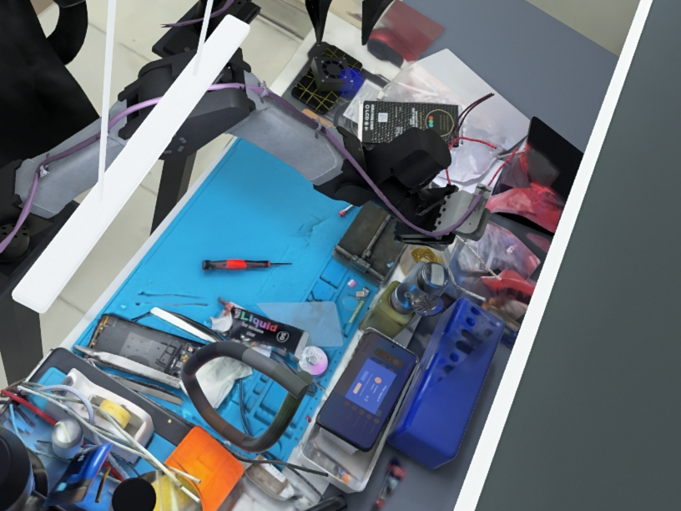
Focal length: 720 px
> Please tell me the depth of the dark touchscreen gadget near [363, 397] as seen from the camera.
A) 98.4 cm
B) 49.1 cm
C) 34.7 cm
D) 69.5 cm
A) 98.4 cm
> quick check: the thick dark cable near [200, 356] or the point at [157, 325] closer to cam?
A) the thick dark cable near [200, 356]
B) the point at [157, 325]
A) the thick dark cable near [200, 356]
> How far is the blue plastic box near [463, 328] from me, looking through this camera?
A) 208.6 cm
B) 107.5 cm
B) 107.5 cm
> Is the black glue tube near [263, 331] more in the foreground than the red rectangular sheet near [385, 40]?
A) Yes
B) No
A) Yes
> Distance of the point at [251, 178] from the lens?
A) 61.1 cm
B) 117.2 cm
B) 117.2 cm
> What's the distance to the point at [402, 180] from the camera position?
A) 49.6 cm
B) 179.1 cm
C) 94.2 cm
C) 94.2 cm
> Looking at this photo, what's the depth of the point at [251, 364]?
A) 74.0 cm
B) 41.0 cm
A) 74.0 cm
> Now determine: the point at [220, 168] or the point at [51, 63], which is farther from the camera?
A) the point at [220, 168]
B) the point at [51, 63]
B) the point at [51, 63]
